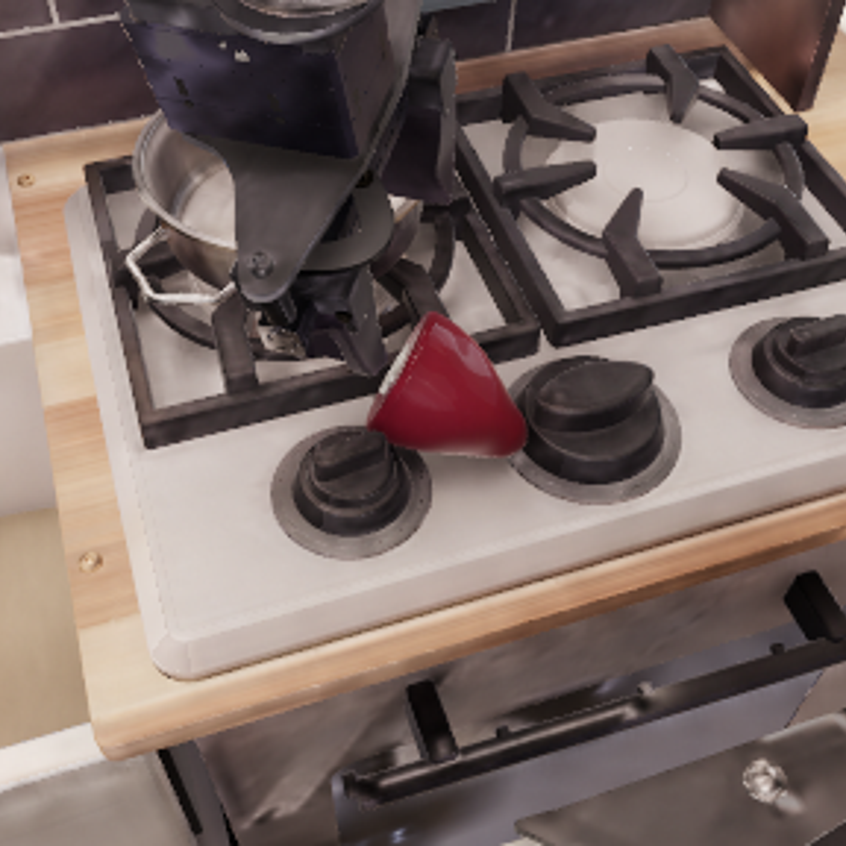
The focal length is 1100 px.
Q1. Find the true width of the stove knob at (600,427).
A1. 0.043 meters

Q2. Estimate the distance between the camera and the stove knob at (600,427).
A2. 0.337 meters

